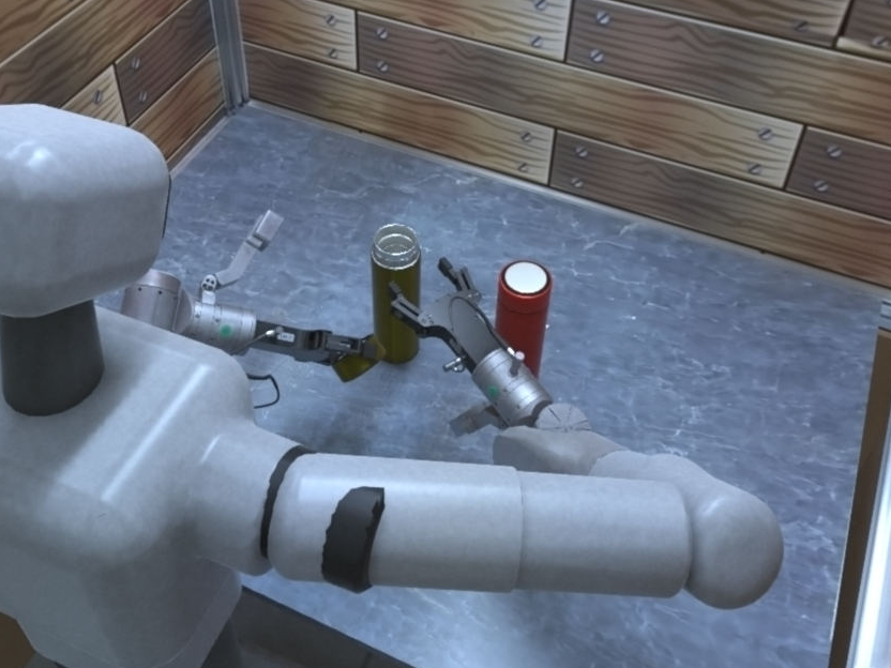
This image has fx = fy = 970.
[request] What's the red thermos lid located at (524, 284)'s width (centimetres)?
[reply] about 6.5 centimetres
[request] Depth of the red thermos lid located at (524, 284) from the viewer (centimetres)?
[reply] about 117.6 centimetres
